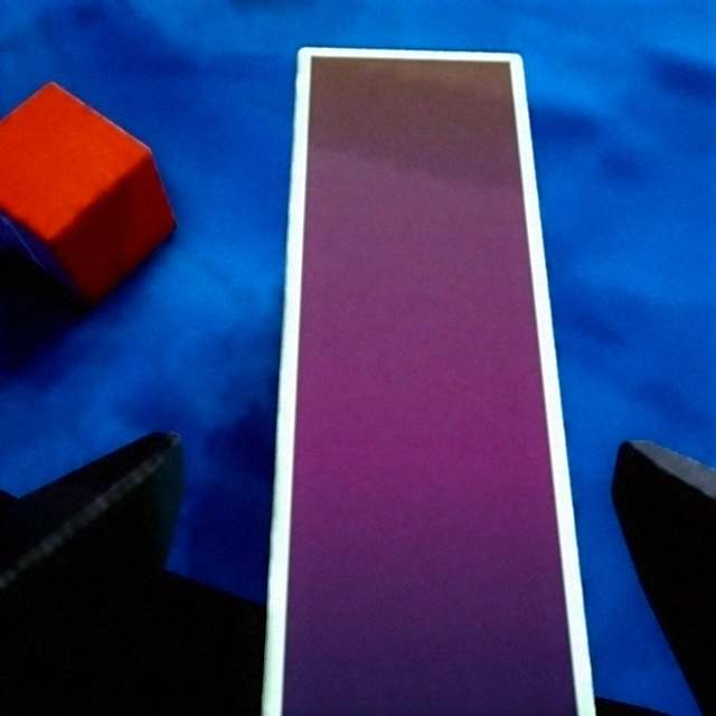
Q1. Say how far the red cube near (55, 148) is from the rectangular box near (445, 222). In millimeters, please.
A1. 91 mm

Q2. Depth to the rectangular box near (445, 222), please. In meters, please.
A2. 0.104 m

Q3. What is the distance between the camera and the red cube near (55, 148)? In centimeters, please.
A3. 14.8 cm

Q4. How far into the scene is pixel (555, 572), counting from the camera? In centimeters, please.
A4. 8.4 cm

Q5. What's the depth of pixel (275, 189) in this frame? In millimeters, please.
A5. 182 mm

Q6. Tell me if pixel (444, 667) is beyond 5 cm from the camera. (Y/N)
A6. Y

